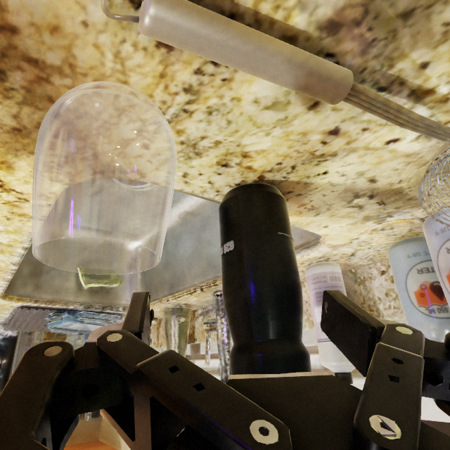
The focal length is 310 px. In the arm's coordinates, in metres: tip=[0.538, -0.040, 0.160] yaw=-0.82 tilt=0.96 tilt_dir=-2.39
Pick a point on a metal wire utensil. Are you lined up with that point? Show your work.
Metal wire utensil: pixel (299, 70)
Going straight down, the gripper lands at: (219, 111)
Error right in the picture ≈ 0.034 m
Error up in the picture ≈ 0.054 m
Picture right, in the arm's axes = (cos(yaw), sin(yaw)) = (cos(-0.82), sin(-0.82)) = (0.682, -0.731)
Picture up, in the arm's axes = (-sin(yaw), cos(yaw)) = (0.731, 0.682)
Move = error right · picture right + error up · picture up = 0.034 · (0.682, -0.731) + 0.054 · (0.731, 0.682) = (0.063, 0.012) m
Target = tip + move = (0.538, -0.040) + (0.063, 0.012) = (0.601, -0.028) m
Distance to move = √(0.063² + 0.012²) = 0.064 m
Lined up (within 0.02 m)? 0.064 ≥ 0.02, so no
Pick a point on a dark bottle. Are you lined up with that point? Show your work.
Dark bottle: pixel (259, 262)
Going straight down, the gripper lands at: (219, 111)
Error right in the picture ≈ 0.041 m
Error up in the picture ≈ -0.083 m
Picture right, in the arm's axes = (cos(yaw), sin(yaw)) = (cos(-0.82), sin(-0.82)) = (0.682, -0.731)
Picture up, in the arm's axes = (-sin(yaw), cos(yaw)) = (0.731, 0.682)
Move = error right · picture right + error up · picture up = 0.041 · (0.682, -0.731) + (-0.083) · (0.731, 0.682) = (-0.033, -0.087) m
Target = tip + move = (0.538, -0.040) + (-0.033, -0.087) = (0.505, -0.127) m
Distance to move = √((-0.033)² + (-0.087)²) = 0.093 m
Lined up (within 0.02 m)? 0.093 ≥ 0.02, so no
